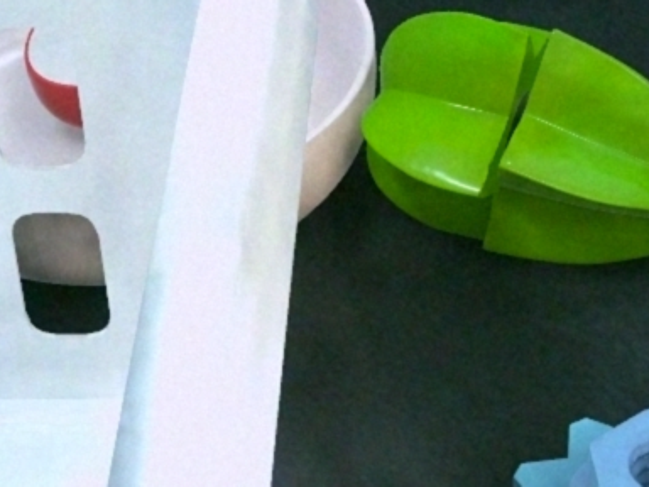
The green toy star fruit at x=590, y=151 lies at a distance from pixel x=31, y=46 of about fourteen centimetres.
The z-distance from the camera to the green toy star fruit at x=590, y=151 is thirty-eight centimetres.
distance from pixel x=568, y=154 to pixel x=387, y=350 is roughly five centimetres
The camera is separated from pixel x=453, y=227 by forty-one centimetres.
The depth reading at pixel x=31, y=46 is forty-three centimetres.
